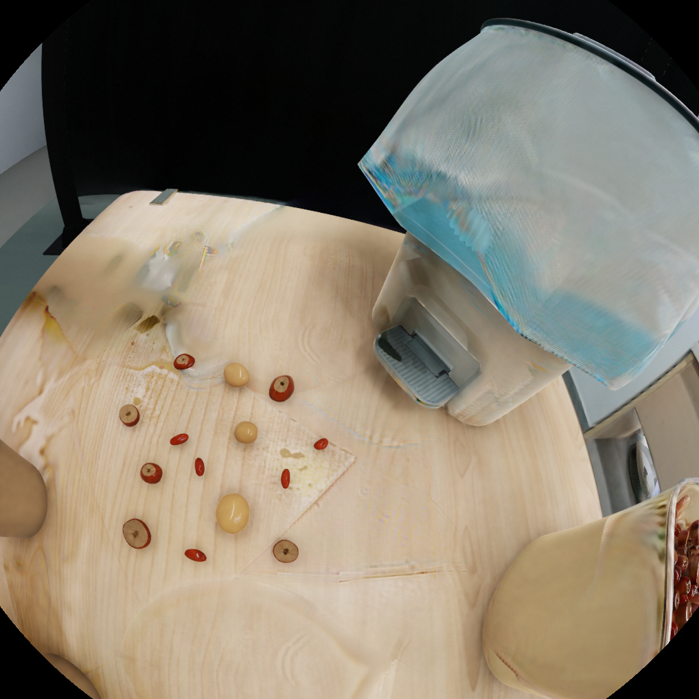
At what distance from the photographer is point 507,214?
4.34 inches

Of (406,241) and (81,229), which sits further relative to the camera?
(81,229)

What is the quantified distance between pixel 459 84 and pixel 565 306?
119 millimetres

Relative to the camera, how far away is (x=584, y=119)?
2.56 inches

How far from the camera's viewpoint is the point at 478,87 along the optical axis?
9.3 centimetres

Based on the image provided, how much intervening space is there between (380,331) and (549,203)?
17.2 centimetres

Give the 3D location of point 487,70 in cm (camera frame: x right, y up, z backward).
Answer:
(6.4, 13.0, -8.5)

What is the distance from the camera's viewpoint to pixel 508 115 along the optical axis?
0.089 metres

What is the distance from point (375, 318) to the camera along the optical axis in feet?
0.830

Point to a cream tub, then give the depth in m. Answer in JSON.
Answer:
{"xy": [551, 592], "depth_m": 0.100}

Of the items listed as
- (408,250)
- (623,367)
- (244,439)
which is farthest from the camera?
(408,250)

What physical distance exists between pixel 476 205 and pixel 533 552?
22.6 centimetres

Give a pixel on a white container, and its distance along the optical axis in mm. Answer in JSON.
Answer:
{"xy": [574, 141], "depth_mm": 72}

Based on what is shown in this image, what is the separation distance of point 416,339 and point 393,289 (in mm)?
42

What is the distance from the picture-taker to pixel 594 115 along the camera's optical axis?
6.1 cm

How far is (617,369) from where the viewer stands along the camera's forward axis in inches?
4.03

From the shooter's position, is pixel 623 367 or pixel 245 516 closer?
pixel 623 367

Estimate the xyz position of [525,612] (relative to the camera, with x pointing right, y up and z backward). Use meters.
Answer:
(0.104, -0.155, -0.105)

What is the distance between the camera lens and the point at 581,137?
70mm
